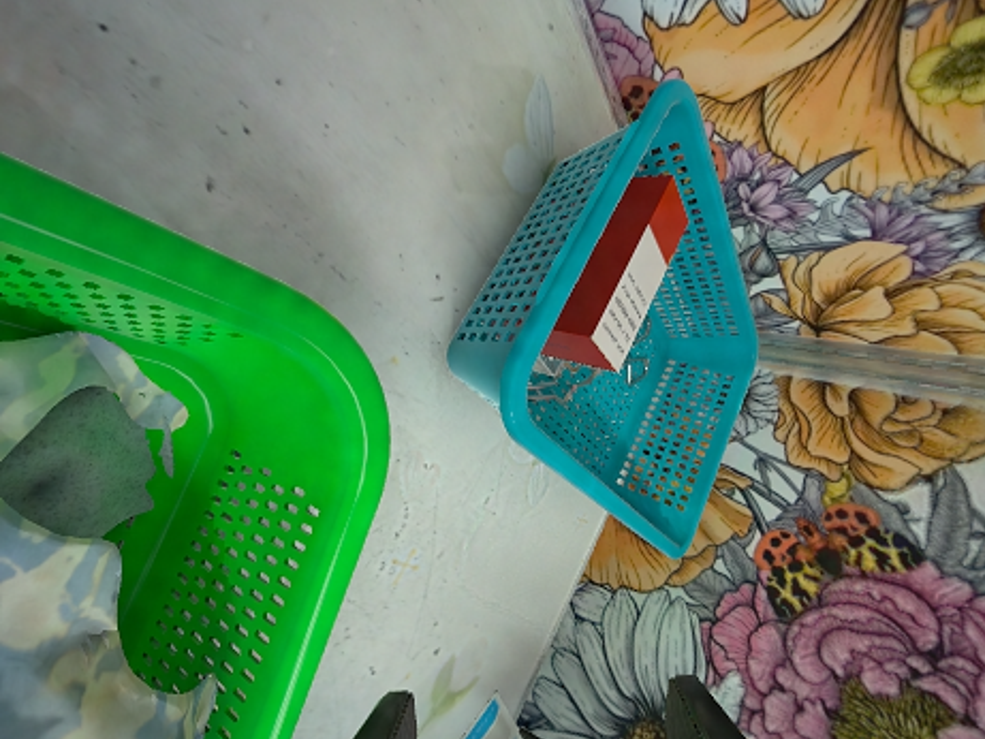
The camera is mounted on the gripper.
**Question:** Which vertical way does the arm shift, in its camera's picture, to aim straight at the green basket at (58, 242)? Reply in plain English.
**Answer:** Judging by the wrist camera, the tool tip reaches alignment with the green basket at (58, 242) by moving up.

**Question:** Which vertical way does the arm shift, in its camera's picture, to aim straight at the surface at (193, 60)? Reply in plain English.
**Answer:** Judging by the wrist camera, the tool tip reaches alignment with the surface at (193, 60) by moving up.

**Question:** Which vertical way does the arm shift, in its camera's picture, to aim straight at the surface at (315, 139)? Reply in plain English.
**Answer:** Judging by the wrist camera, the tool tip reaches alignment with the surface at (315, 139) by moving up.

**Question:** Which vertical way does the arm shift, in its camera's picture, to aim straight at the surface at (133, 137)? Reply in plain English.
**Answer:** Judging by the wrist camera, the tool tip reaches alignment with the surface at (133, 137) by moving up.

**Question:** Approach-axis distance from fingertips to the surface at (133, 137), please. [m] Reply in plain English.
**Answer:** The forward distance from the fingertips along the approach axis to the surface at (133, 137) is 0.151 meters.

